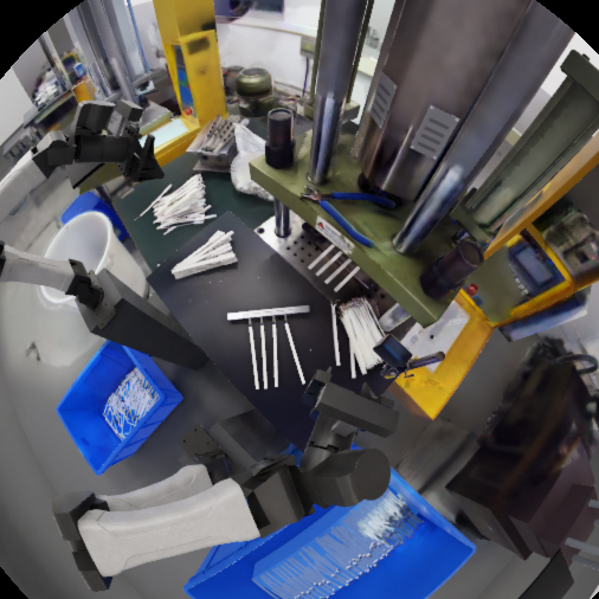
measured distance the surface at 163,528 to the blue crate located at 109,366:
143.5 cm
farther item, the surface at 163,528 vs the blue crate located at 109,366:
the blue crate located at 109,366
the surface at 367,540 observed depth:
56.3 cm
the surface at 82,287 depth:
51.8 cm
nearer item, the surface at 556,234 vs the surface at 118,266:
the surface at 556,234
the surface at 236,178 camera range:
78.5 cm
